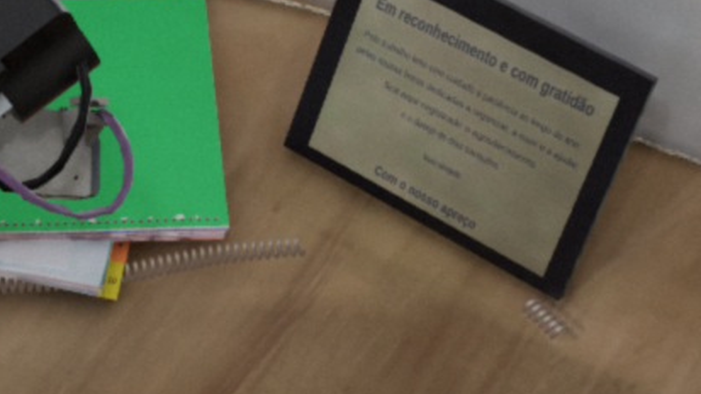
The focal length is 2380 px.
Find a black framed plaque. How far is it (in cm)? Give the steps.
Position in the image: (420, 133)
Edge pixels: (321, 41), (609, 190)
Size in pixels = √((609 − 321)² + (190 − 41)²) = 324 px
Real size ≈ 23.4 cm
Depth = focal length × real size / size in pixels = 2380 × 23.4 / 324 = 171.9 cm
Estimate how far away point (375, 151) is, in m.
1.73
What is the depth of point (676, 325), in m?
1.68
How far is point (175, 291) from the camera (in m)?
1.69
